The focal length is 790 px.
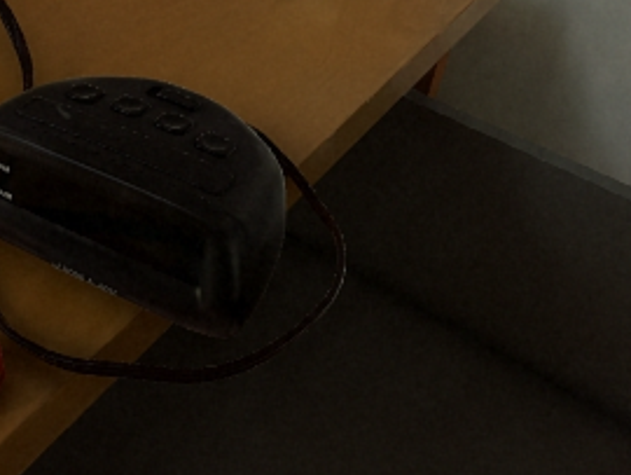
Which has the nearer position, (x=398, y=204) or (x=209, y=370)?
(x=209, y=370)

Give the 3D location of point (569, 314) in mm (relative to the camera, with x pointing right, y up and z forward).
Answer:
(150, -45, 494)

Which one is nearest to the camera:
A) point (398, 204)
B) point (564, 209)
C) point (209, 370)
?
point (209, 370)

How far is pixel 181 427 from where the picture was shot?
0.468 m

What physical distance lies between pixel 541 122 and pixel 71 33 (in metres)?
0.344

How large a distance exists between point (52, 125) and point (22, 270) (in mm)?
47

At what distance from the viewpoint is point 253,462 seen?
46.1 centimetres

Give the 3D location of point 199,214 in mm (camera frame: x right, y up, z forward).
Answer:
(-31, 6, 208)

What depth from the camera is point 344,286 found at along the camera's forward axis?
0.561 meters

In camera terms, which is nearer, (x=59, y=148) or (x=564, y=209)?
(x=59, y=148)

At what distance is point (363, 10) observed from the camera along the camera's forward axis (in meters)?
0.374

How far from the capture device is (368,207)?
0.530 metres

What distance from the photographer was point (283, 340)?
8.78 inches

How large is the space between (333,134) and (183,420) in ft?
0.774

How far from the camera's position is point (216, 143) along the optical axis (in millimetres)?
230

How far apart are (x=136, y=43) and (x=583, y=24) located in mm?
299

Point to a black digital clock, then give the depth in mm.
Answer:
[155, 216], 214 mm

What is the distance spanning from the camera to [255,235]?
21.7cm
